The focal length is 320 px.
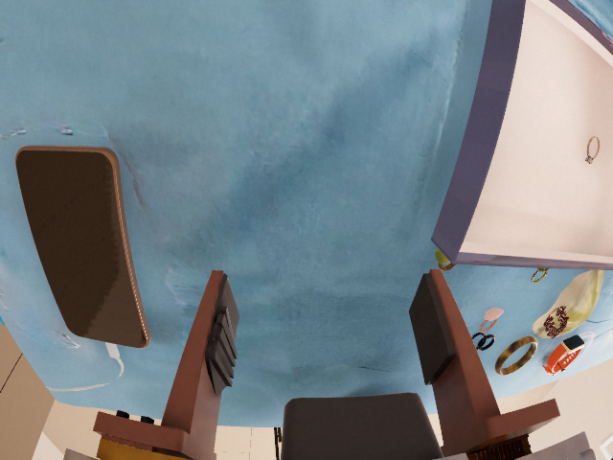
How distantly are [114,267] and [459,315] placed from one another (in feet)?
0.643

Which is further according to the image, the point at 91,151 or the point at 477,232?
the point at 477,232

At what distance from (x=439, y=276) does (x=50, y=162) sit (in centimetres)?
21.3

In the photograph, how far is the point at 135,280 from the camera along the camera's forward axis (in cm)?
19.1

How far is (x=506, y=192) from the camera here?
0.201 metres

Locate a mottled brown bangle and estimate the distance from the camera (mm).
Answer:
[527, 356], 310 mm

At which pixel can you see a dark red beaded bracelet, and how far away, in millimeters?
[553, 334], 306 millimeters

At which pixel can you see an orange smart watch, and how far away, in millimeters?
(577,343), 312 millimeters

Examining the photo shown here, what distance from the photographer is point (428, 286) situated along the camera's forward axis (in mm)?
109

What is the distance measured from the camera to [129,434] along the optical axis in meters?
0.061

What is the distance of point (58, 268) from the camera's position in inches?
6.89

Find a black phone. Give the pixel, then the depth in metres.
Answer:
[95,227], 0.166 metres

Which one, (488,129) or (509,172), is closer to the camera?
(488,129)

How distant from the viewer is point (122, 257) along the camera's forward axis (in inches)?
7.00

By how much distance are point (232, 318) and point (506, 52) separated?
196 mm

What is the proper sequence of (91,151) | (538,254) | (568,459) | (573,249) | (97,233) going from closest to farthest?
1. (568,459)
2. (91,151)
3. (97,233)
4. (538,254)
5. (573,249)

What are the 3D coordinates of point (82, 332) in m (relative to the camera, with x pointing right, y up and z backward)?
(-0.180, -0.082, -0.203)

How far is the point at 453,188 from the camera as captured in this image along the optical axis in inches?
7.45

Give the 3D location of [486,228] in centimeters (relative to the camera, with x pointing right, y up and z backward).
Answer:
(13.5, 0.1, -21.4)

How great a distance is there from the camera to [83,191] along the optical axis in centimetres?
15.5

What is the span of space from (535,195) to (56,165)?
0.336 metres
